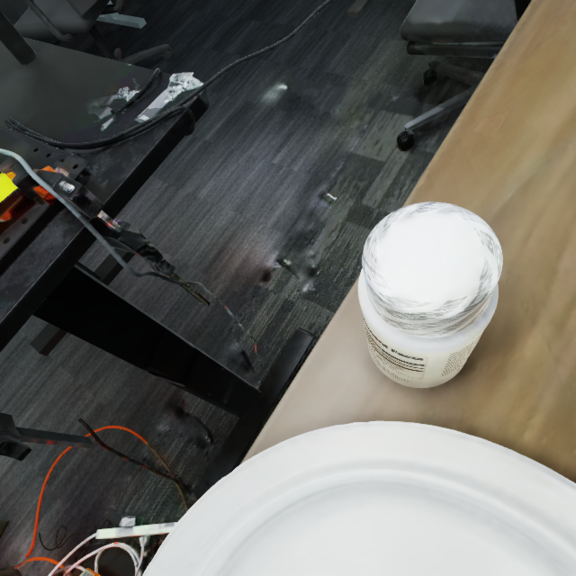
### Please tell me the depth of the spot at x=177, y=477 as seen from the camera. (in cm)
About 122.7 cm from the camera.

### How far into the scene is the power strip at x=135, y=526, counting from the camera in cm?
Roughly 114.4 cm from the viewpoint.

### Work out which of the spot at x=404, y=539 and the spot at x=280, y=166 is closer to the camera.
The spot at x=404, y=539 is closest.

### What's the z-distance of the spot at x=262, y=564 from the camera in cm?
15.8 cm, roughly.

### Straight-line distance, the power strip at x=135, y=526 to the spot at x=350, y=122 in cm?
Just about 174.9 cm.

